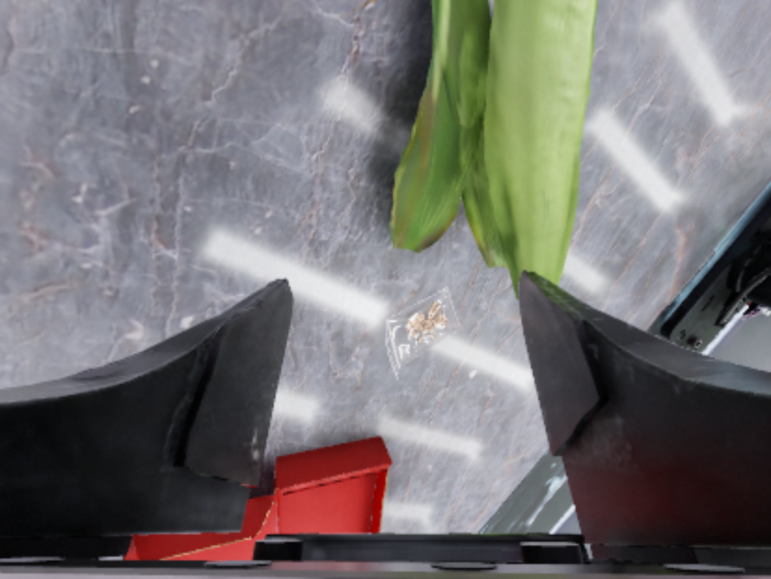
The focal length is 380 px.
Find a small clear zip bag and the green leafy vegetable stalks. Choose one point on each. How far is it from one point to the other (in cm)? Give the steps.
Small clear zip bag: pixel (423, 323), depth ≈ 25.2 cm
Green leafy vegetable stalks: pixel (475, 112), depth ≈ 18.0 cm
Offset across the image ≈ 11.0 cm
Depth offset = 25.2 - 18.0 = 7.2 cm
Distance = sqrt(offset across the image^2 + depth offset^2) = sqrt(11.0^2 + 7.2^2) = 13.1 cm
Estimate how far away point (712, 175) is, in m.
0.30
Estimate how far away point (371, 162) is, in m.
0.20
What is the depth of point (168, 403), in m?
0.08
